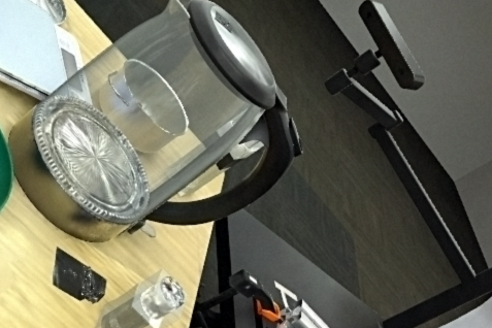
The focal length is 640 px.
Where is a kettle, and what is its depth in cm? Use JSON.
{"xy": [164, 124], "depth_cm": 56.1}
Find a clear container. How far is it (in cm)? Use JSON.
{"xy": [153, 303], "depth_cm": 56.5}
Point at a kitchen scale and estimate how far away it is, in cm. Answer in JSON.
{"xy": [27, 47], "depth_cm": 71.1}
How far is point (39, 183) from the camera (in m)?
0.608
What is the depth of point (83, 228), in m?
0.632
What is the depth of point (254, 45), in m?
0.609
